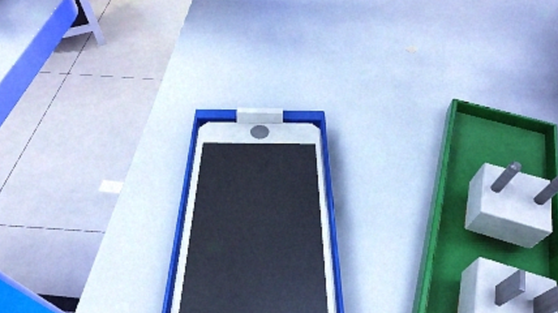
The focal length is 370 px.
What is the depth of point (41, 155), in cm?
110.5
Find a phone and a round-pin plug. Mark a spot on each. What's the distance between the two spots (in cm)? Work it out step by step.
Phone: pixel (277, 214), depth ≈ 15.2 cm
Round-pin plug: pixel (497, 202), depth ≈ 14.2 cm
Gap in the image plane ≈ 8.4 cm
Depth gap = 15.2 - 14.2 = 1.0 cm
Total distance = √(gap in the image plane² + depth gap²) = √(8.4² + 1.0²) = 8.5 cm
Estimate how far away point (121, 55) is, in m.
1.369
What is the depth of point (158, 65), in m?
1.343
